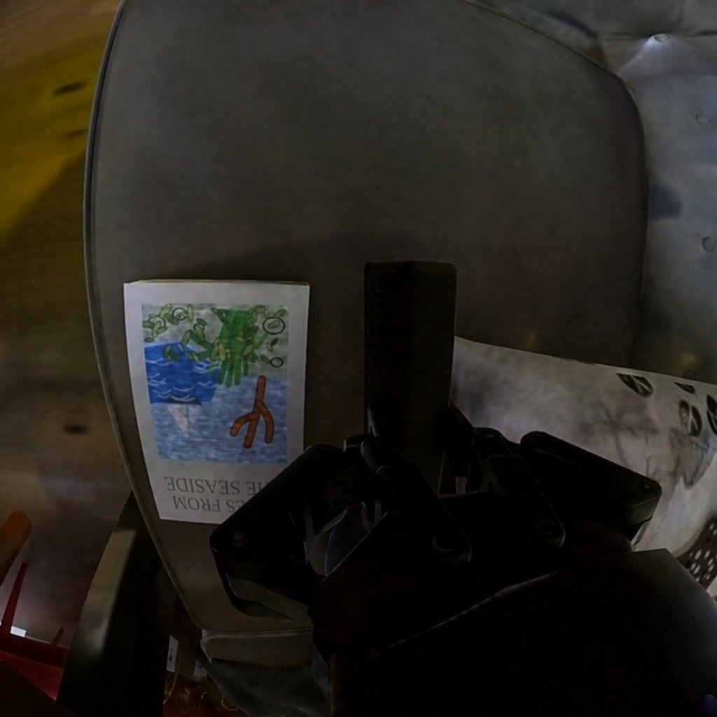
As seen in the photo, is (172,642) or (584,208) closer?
(584,208)

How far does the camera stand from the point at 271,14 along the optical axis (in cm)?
17.3

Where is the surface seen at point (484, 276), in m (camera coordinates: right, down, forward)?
(0.105, -0.068, 0.273)

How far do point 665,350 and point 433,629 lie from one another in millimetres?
473

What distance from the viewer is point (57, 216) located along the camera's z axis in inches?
19.98

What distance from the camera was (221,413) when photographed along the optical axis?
23.0 cm

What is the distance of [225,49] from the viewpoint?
0.175 m

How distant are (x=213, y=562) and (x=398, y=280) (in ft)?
1.125

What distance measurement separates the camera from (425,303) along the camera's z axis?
13.6 centimetres

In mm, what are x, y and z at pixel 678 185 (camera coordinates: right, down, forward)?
(389, -210, 259)

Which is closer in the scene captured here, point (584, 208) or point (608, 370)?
point (608, 370)

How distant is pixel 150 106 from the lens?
7.02 inches

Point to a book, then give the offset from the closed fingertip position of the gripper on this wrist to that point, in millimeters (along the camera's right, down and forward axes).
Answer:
[224, 426], offset (-121, 18, 64)

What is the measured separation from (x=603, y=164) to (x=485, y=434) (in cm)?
34.9

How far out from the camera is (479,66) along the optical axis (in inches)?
8.59

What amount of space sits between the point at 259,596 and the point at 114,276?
0.809ft

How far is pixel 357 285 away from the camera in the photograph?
0.252 meters

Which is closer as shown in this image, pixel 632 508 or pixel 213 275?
pixel 632 508
